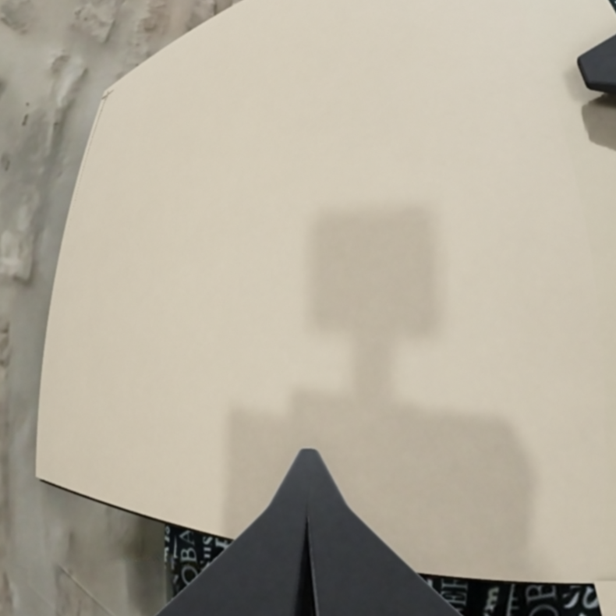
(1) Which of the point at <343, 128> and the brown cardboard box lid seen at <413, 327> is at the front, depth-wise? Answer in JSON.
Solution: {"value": "brown cardboard box lid seen at <413, 327>"}
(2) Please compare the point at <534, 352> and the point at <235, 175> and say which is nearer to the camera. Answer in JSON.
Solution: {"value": "point at <534, 352>"}
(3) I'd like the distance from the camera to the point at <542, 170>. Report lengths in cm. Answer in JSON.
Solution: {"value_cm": 13.7}
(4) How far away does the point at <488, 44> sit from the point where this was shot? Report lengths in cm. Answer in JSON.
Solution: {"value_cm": 15.9}
